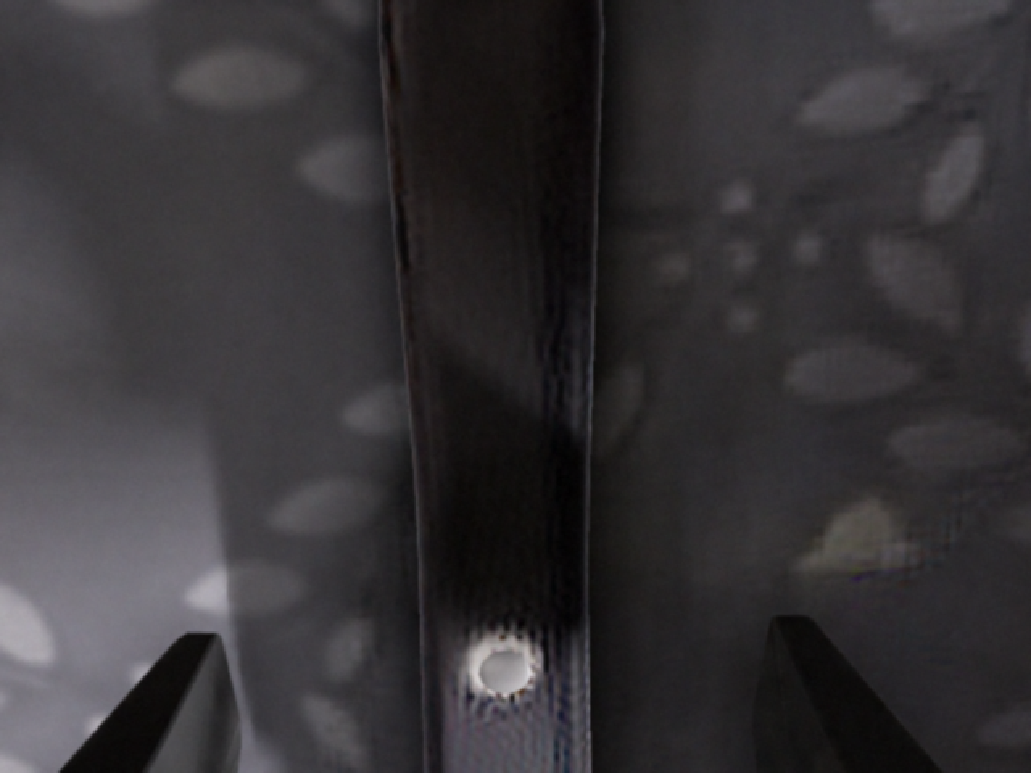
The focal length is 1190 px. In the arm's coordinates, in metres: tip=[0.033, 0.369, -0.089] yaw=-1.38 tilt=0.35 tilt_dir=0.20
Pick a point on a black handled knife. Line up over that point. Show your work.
Black handled knife: at (485, 443)
Going straight down, the gripper lands at: (494, 641)
Error right in the image ≈ 0.000 m
Error up in the image ≈ 0.019 m
Image right, in the arm's axes = (cos(yaw), sin(yaw)) = (cos(-1.38), sin(-1.38)) = (0.190, -0.982)
Image up, in the arm's axes = (-sin(yaw), cos(yaw)) = (0.982, 0.190)
Move = error right × image right + error up × image up = 0.000 × (0.190, -0.982) + 0.019 × (0.982, 0.190) = (0.019, 0.004) m
New position = tip + move = (0.033, 0.369) + (0.019, 0.004) = (0.052, 0.373) m
Distance to move = √(0.019² + 0.004²) = 0.019 m
Lined up before the move (within 0.02 m)? 0.019 < 0.02, so yes
